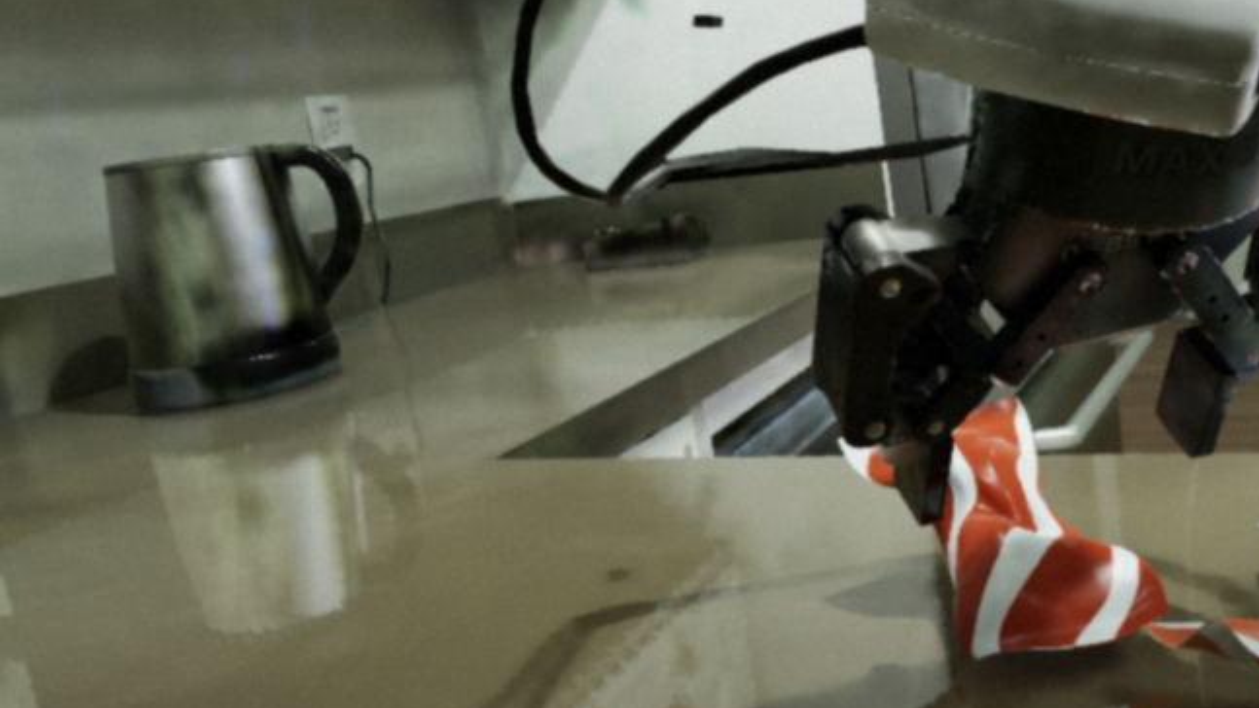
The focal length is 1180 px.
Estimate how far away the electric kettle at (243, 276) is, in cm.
96.4
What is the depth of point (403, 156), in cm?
157.0
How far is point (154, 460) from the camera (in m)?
0.80
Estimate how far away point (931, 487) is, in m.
0.33
